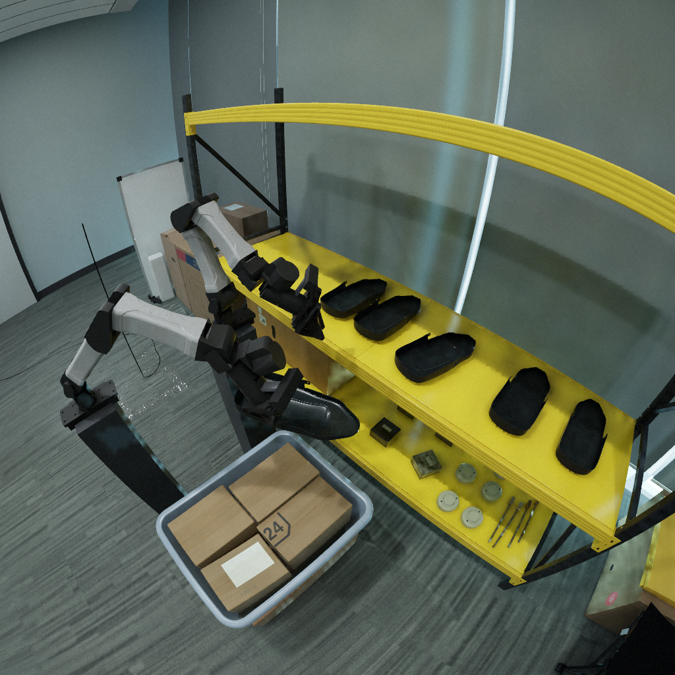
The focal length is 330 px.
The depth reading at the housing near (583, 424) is 32.1 inches.
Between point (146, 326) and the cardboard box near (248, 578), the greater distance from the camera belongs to the cardboard box near (248, 578).
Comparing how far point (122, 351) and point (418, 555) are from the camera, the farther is point (122, 351).
